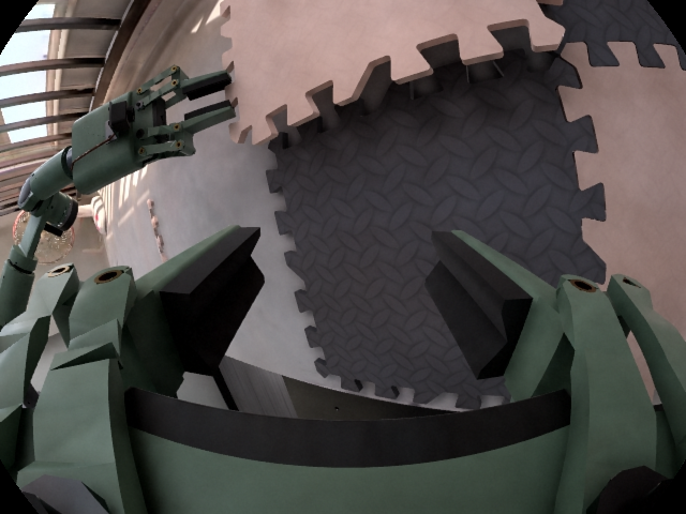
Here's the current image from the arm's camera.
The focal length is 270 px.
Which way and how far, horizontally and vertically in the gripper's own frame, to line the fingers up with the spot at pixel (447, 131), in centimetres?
The sideways and vertical offset from the gripper's axis to the spot at pixel (447, 131) is 7.5 cm to the right and 5.8 cm up.

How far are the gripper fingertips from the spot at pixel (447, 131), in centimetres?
The fingertips are 13.8 cm from the spot at pixel (447, 131).

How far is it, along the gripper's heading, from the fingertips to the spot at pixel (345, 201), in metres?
0.145 m in the pointing direction.

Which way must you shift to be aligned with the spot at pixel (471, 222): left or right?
My answer: right.

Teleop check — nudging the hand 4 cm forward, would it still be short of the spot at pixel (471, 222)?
Yes

